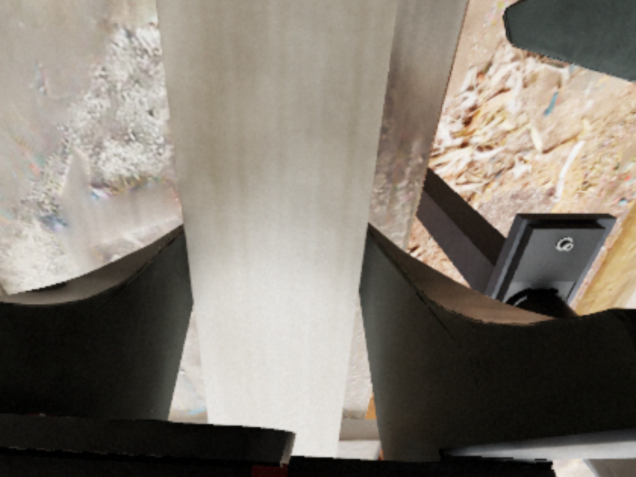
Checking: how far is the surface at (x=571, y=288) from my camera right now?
Approx. 44.1 centimeters.
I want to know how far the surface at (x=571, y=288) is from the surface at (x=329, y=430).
Approx. 37.2 centimeters.
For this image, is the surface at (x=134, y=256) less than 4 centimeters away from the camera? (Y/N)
N.
